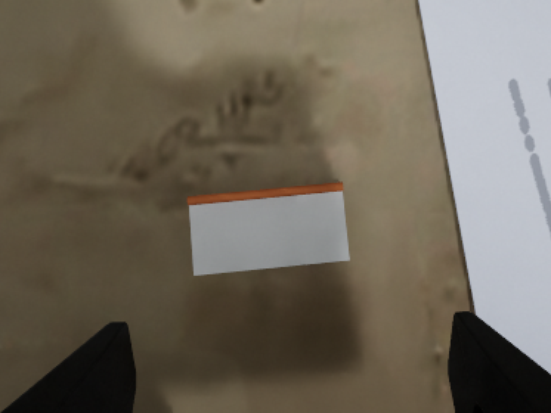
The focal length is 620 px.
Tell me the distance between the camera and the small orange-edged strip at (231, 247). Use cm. 15.8 cm
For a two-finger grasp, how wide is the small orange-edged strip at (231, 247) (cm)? 2.0 cm
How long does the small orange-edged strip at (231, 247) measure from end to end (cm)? 4.0 cm
